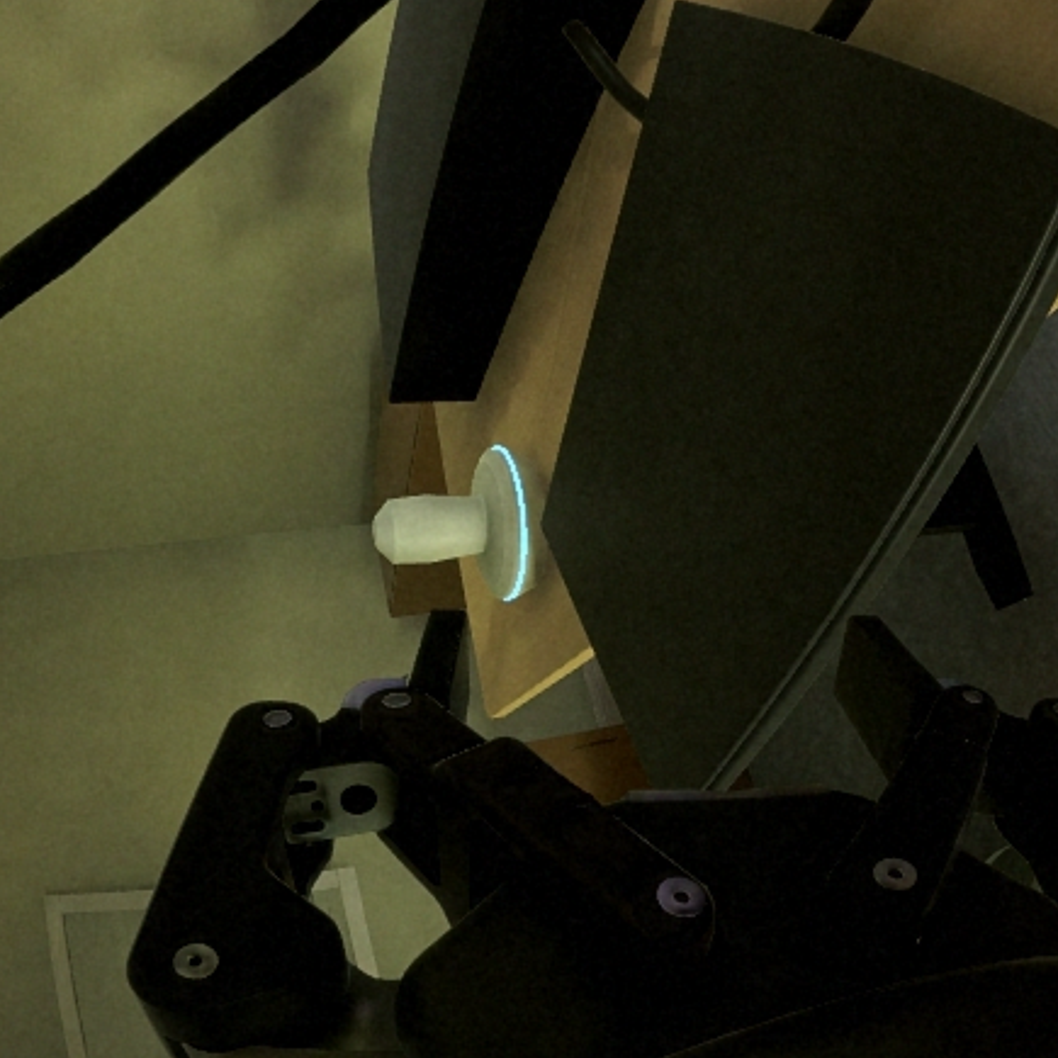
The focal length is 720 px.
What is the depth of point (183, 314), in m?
1.623
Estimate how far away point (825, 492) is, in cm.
22.7
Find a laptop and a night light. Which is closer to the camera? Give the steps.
Laptop: at (760, 361), depth ≈ 25.3 cm
Night light: at (400, 533), depth ≈ 53.1 cm
Depths: 25.3 < 53.1
Closer to the camera: laptop
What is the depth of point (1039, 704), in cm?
10.9
